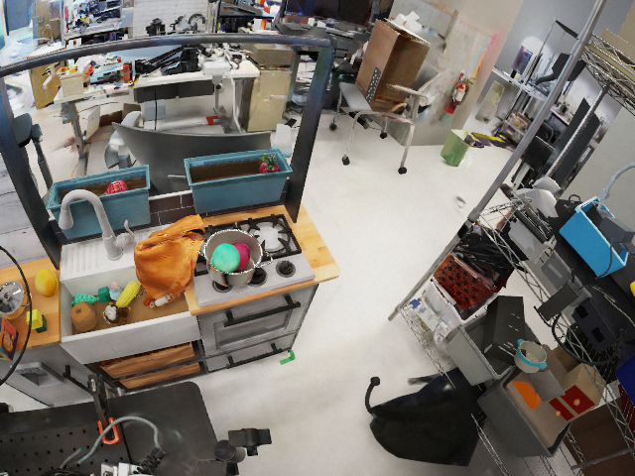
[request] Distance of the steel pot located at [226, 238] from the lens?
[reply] 28.4 inches
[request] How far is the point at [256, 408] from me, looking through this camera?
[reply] 40.9 inches
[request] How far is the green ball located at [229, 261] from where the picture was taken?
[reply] 24.7 inches
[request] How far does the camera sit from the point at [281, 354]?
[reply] 47.6 inches
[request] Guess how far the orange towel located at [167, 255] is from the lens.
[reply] 24.4 inches
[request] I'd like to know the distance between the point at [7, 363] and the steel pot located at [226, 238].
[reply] 27.8 inches
